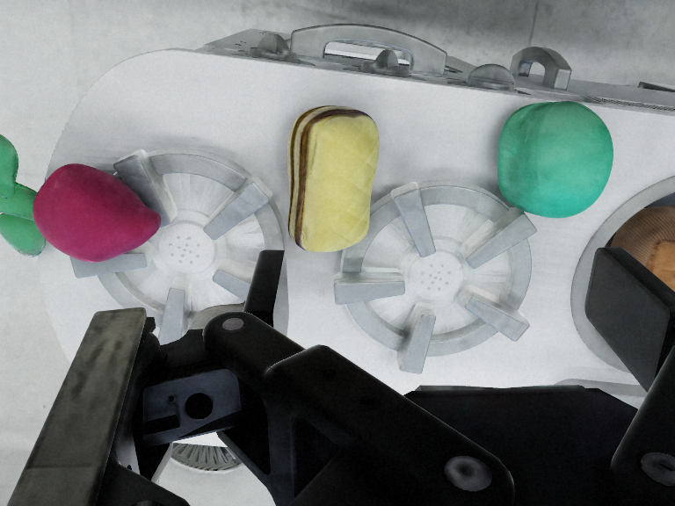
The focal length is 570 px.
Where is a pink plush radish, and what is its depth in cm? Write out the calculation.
Location: (96, 226)
Edges: (55, 248), (85, 165)
Apparent size = √((85 - 55)² + (248 - 165)²) = 88 px
Real size ≈ 5.3 cm
Distance from the camera = focal length · real size / apparent size = 570 · 5.3 / 88 = 34.3 cm
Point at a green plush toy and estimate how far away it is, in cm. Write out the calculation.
Location: (541, 150)
Edges: (555, 101), (555, 218)
Apparent size = 218 - 101 = 117 px
Real size ≈ 6.7 cm
Distance from the camera = focal length · real size / apparent size = 570 · 6.7 / 117 = 32.6 cm
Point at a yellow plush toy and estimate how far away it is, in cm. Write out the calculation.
Location: (323, 169)
Edges: (333, 105), (333, 251)
Apparent size = 251 - 105 = 146 px
Real size ≈ 8.5 cm
Distance from the camera = focal length · real size / apparent size = 570 · 8.5 / 146 = 33.2 cm
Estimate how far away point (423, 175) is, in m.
0.374
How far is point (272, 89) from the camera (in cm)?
35.0
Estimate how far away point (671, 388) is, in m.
0.088
